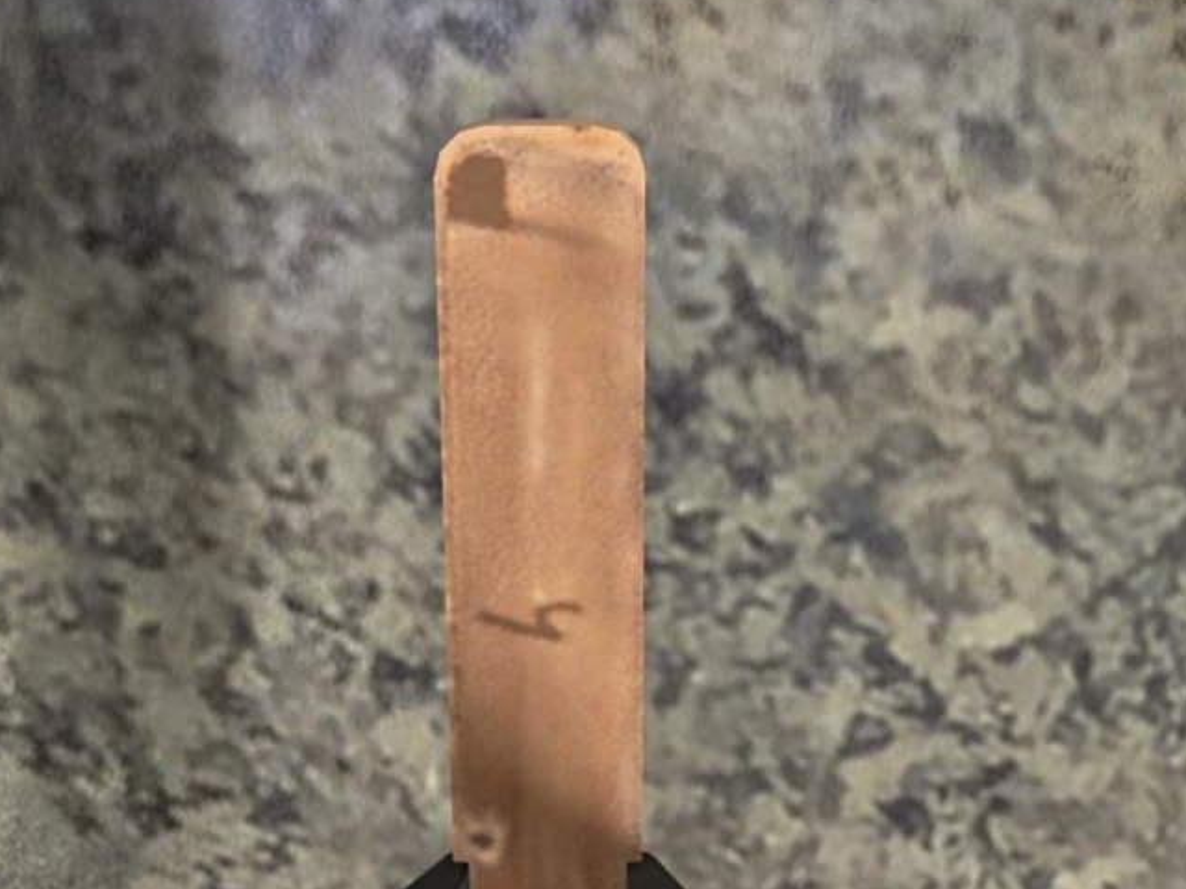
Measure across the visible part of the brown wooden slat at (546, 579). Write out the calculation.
Real size ≈ 2.1 cm
Opposite edges: (445, 579), (643, 579)
Size in pixels = 643 - 445 = 198 px
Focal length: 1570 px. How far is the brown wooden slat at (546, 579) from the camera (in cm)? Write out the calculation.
Distance from the camera = focal length * real size / size in pixels = 1570 * 2.1 / 198 = 16.7 cm
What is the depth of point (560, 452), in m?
0.160
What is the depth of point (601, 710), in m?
0.167
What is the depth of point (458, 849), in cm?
17.1
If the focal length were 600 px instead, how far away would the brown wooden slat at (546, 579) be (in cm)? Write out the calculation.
Distance from the camera = focal length * real size / size in pixels = 600 * 2.1 / 198 = 6.4 cm
